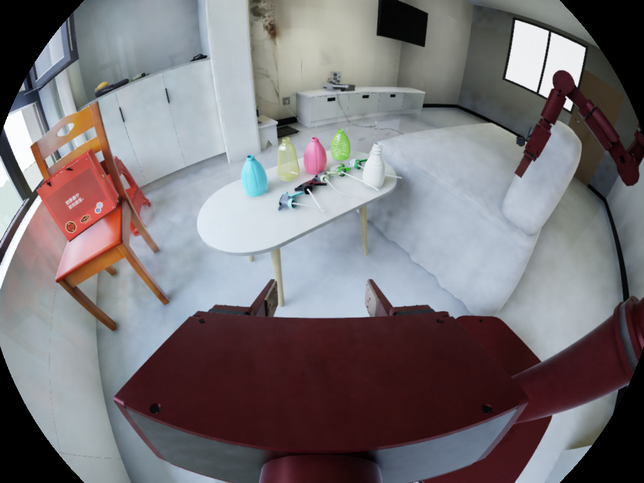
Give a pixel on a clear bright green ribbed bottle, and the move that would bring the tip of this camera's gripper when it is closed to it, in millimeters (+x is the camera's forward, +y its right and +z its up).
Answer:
(338, 148), offset (708, 66, 427)

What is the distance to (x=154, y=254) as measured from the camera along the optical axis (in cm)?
110.4

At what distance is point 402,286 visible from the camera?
100.2 centimetres

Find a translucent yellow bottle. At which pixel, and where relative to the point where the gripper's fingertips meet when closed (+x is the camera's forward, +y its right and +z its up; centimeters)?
(284, 171), offset (59.5, -13.2, 29.1)

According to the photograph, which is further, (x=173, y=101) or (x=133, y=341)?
(x=173, y=101)

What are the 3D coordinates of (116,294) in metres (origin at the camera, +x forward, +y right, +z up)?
(0.899, -1.117, -0.289)

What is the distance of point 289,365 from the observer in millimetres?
78

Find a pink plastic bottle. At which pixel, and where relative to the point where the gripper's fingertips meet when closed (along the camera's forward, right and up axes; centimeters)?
[313, 156], offset (61.3, -3.1, 35.4)

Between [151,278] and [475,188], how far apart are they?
4.701 feet

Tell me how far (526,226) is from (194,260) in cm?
150.5

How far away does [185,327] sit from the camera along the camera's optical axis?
0.313 feet

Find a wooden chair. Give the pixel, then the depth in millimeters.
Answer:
(95, 241), 601 millimeters

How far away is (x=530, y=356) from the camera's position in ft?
1.65

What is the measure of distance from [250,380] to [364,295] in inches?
37.27

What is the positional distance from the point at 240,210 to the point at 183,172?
4.592 ft

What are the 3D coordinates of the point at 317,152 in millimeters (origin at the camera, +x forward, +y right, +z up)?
(806, -17, 323)

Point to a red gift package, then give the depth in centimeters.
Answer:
(88, 200), 61.3 centimeters

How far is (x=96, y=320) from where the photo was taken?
2.540 ft

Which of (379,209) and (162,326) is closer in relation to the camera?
(162,326)

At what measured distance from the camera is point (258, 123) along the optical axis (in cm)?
178.5

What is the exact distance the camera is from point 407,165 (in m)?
0.98
